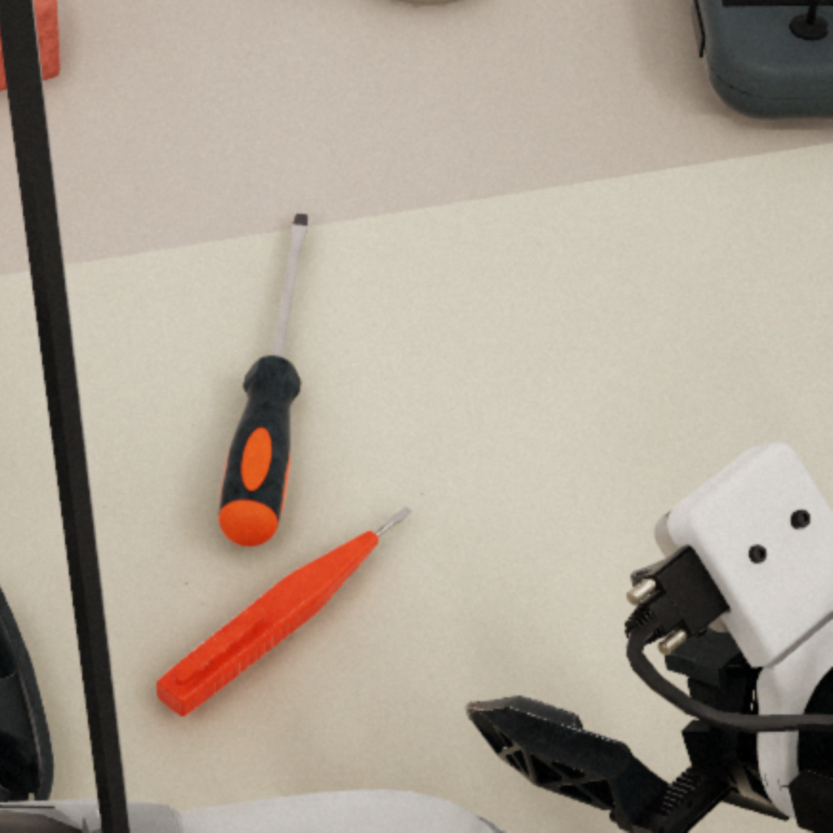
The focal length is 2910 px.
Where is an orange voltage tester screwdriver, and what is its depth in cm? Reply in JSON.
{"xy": [318, 589], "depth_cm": 106.1}
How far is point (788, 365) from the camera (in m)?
1.156
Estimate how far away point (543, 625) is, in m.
1.065
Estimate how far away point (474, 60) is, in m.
1.284
